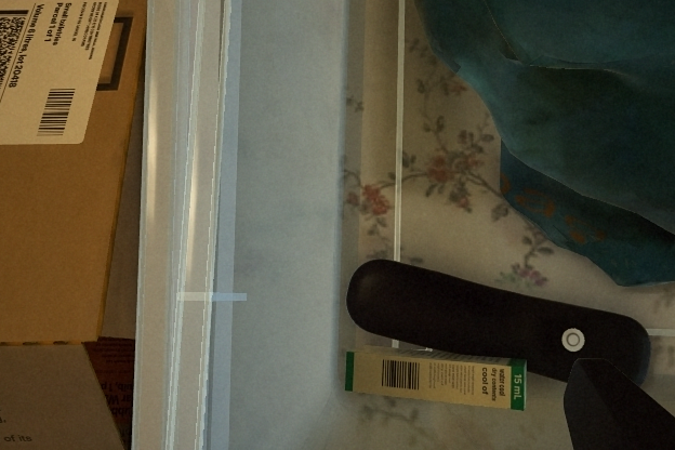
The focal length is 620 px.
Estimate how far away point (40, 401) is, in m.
0.275
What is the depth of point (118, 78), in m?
0.325
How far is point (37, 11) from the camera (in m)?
0.354
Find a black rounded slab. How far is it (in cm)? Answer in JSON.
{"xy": [397, 295], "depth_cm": 39.8}
